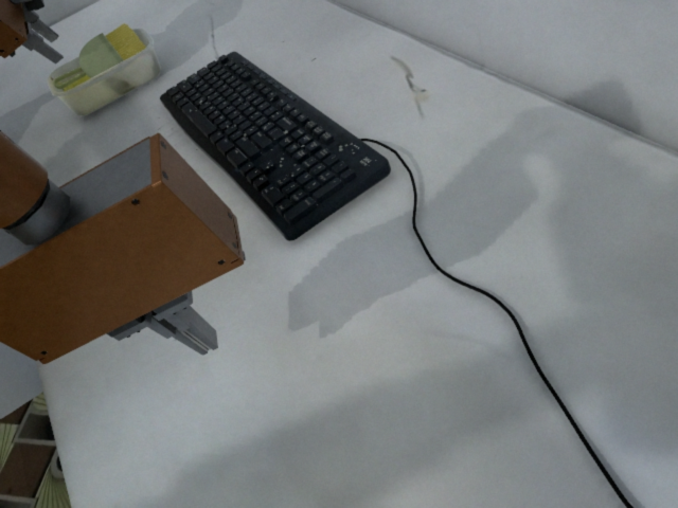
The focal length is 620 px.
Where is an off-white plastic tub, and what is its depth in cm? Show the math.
Location: (127, 77)
Opposite edges: (59, 98), (153, 47)
Apparent size = √((153 - 59)² + (98 - 47)²) = 107 px
Real size ≈ 16.8 cm
Depth = focal length × real size / apparent size = 620 × 16.8 / 107 = 97.3 cm
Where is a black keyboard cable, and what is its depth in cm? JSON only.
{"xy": [515, 322], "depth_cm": 49.8}
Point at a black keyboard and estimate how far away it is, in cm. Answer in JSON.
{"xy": [332, 163], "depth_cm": 68.9}
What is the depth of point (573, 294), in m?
0.507
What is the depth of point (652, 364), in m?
0.447
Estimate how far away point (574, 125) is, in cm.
64.7
